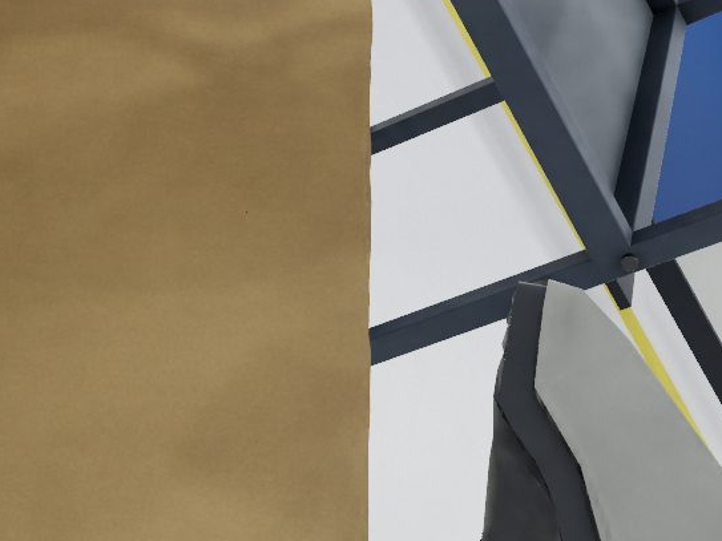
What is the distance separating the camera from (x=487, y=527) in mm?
123

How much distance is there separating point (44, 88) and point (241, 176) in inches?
2.33

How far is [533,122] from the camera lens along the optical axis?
101.0 centimetres

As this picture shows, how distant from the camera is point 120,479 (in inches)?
15.56

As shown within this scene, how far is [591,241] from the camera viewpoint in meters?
1.04

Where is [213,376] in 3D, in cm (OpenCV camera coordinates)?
(-3.3, 2.4, 41.6)

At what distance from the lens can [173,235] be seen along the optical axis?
444 mm

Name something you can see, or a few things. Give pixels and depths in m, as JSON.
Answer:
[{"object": "rack", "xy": [600, 92], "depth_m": 1.155}]

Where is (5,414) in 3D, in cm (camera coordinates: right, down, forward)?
(-7.8, 3.1, 40.5)

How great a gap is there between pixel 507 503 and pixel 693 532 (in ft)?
0.04

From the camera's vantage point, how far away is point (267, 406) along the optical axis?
41.1 cm

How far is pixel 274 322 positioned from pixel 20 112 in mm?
94

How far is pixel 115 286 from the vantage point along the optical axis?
0.43m

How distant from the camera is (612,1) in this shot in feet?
4.12
